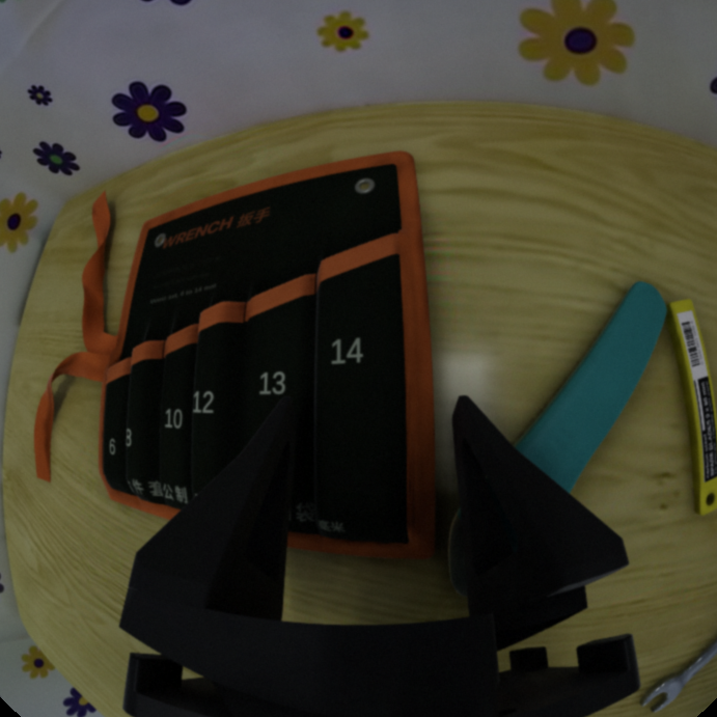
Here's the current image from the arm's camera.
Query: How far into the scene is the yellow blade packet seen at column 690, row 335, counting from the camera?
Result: Somewhere near 0.106 metres.
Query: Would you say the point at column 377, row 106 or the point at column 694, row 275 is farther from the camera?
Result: The point at column 377, row 106 is more distant.
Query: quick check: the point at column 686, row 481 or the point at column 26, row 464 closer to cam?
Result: The point at column 686, row 481 is closer to the camera.
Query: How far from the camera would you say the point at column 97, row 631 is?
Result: 0.166 metres.
